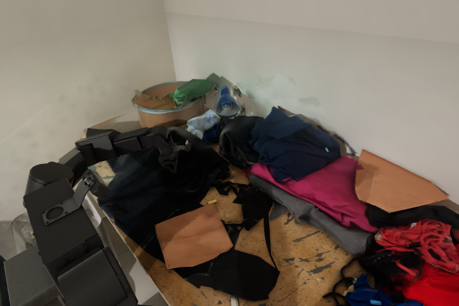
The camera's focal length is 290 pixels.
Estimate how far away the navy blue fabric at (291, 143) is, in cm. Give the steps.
Real span ≈ 25.3 cm
Endpoints: (267, 164), (313, 126)
Apparent span = √((313 - 267)² + (164 - 126)²) = 60 px
Depth = focal length × real span / apparent span = 290 × 25.3 / 60 = 122.3 cm
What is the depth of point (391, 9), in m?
0.905
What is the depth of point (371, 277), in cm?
87.3
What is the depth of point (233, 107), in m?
1.521
